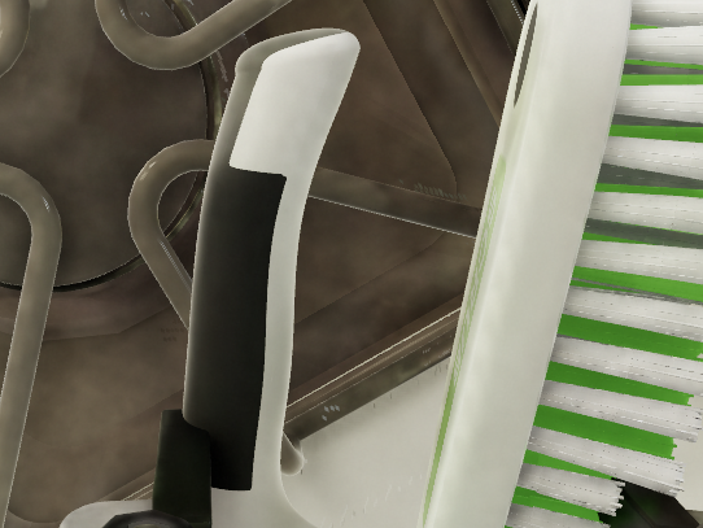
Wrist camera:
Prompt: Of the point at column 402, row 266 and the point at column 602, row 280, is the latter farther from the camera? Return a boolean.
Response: false

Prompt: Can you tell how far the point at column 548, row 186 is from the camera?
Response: It's 12.7 centimetres away.

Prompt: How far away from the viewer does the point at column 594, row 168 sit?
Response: Maybe 12.6 centimetres.

